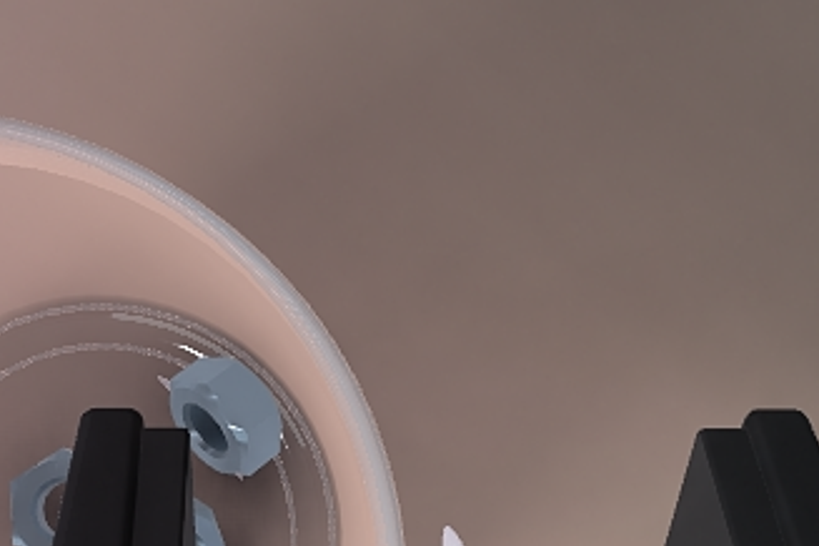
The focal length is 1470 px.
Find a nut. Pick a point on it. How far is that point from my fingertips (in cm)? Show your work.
Where the fingertips would meet: pixel (430, 531), depth ≈ 10.5 cm
Nut: pixel (209, 404), depth ≈ 23.4 cm
Forward = object depth − fingertip depth = 23.4 − 10.5 = 12.9 cm
Right of the fingertips ≈ -2.1 cm
Down from the fingertips ≈ -0.6 cm
Total distance = √(forward² + right² + down²) = √(12.9² + (-2.1)² + (-0.6)²) = 13.1 cm
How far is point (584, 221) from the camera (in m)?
0.258
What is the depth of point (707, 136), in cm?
26.0
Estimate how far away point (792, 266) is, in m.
0.258
